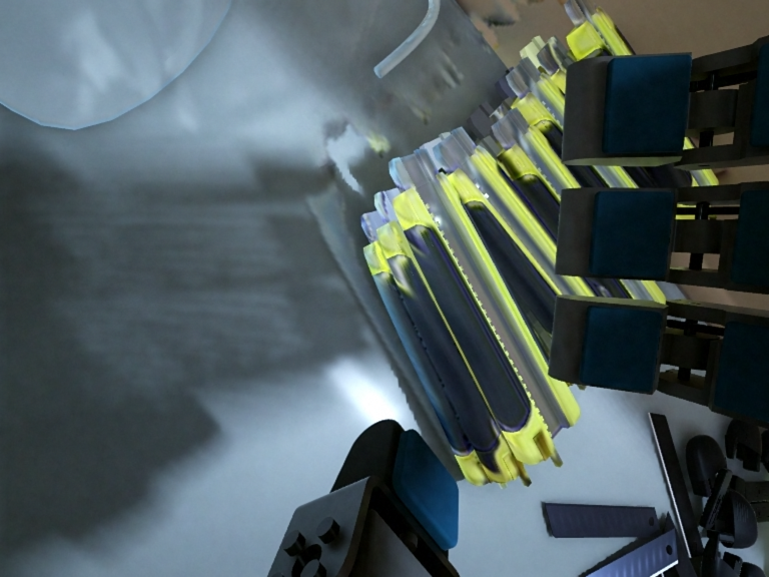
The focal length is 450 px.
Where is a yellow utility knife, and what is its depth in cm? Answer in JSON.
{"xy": [469, 281], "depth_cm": 18.2}
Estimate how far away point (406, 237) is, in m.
0.19
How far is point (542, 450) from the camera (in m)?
0.18
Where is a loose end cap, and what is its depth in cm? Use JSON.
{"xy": [706, 450], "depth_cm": 29.8}
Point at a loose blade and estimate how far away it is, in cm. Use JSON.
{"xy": [668, 448], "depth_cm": 29.4}
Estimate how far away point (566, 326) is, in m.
0.13
